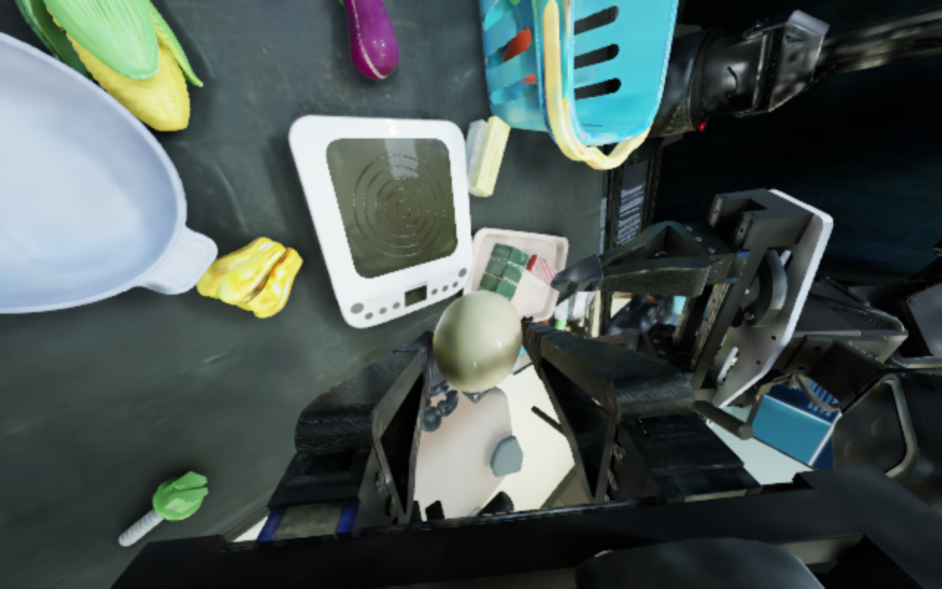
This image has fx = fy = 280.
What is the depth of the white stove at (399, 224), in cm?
25.7
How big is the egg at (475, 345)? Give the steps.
True span ≈ 4.9 cm
Edge pixels: (454, 387), (501, 294)
Span in the image = √((501 - 454)² + (387 - 294)²) = 104 px
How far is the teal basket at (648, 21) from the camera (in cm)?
30.4
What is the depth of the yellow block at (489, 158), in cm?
29.1
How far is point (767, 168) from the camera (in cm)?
50.8
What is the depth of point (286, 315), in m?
0.25
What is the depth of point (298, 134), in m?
0.19
